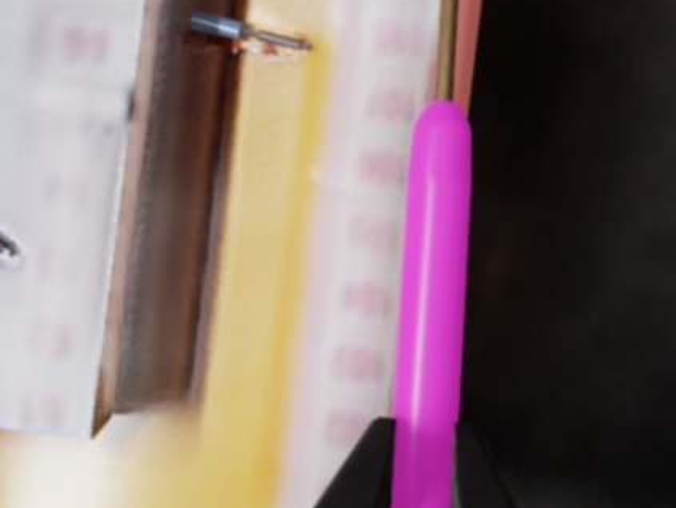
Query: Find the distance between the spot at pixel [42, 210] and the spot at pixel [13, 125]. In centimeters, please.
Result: 1.3 centimeters
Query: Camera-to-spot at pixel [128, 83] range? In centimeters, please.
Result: 10.9 centimeters
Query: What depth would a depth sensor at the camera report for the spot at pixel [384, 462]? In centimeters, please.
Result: 9.3 centimeters
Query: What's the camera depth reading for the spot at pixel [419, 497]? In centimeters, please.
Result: 10.5 centimeters
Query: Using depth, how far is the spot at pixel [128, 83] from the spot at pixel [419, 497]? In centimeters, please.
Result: 7.0 centimeters
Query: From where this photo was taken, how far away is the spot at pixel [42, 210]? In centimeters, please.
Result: 11.2 centimeters
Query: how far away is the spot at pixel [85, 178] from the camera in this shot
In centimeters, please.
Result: 11.1 centimeters
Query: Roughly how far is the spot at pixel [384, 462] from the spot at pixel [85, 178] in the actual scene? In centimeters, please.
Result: 5.7 centimeters
